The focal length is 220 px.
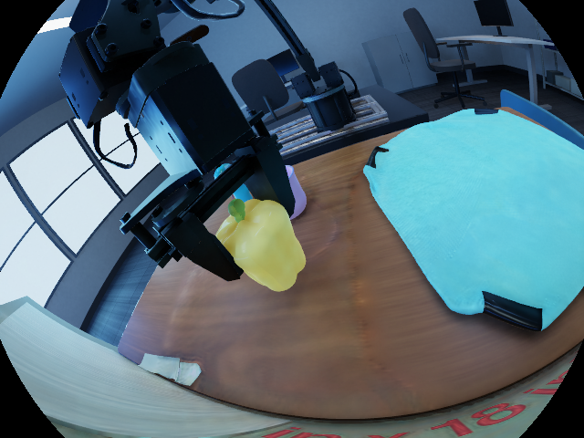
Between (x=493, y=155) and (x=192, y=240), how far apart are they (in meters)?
0.284

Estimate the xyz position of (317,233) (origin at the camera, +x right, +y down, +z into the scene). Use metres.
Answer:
(0.024, 0.014, 0.210)

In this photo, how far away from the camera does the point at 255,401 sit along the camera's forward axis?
11.0 cm

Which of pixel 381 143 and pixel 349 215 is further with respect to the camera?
pixel 381 143

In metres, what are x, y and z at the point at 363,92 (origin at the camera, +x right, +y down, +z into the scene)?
(0.252, -0.445, 0.648)

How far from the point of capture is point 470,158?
6.88 inches

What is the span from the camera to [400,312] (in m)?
0.118

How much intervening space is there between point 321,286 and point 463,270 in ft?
0.348

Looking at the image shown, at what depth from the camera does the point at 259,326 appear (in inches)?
6.23

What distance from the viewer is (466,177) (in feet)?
0.529

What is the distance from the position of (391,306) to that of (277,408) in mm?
100

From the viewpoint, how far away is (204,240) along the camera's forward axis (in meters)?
0.095

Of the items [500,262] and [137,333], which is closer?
[500,262]

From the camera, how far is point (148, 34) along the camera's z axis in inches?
2.02

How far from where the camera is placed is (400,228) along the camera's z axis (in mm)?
162

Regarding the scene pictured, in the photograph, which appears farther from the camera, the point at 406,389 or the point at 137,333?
the point at 137,333

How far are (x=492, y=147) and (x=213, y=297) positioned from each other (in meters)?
0.357

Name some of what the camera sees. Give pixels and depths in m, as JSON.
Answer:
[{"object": "yellow bell pepper", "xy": [263, 243], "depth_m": 0.109}, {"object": "turquoise cloth", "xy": [474, 197], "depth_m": 0.142}]
